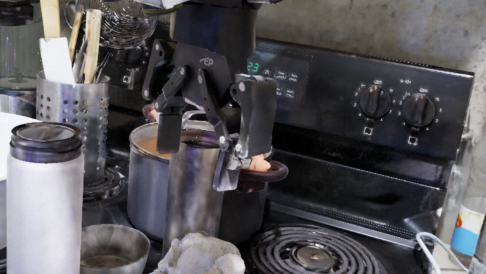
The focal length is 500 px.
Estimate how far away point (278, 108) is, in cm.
88.7
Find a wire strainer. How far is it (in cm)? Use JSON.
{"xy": [109, 53], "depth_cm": 90.9}
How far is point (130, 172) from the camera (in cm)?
77.1
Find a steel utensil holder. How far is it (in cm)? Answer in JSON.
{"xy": [102, 87], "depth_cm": 83.7}
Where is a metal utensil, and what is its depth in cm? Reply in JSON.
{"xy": [80, 67], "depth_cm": 79.2}
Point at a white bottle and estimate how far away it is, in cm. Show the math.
Position in the image: (59, 161)
Edges: (7, 197), (82, 197)
Size in the image = 82 - 7 = 75 px
Physical size ≈ 7.0 cm
Distance = focal length · physical size / size in the image = 500 · 7.0 / 75 = 46.7 cm
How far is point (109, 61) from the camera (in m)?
0.998
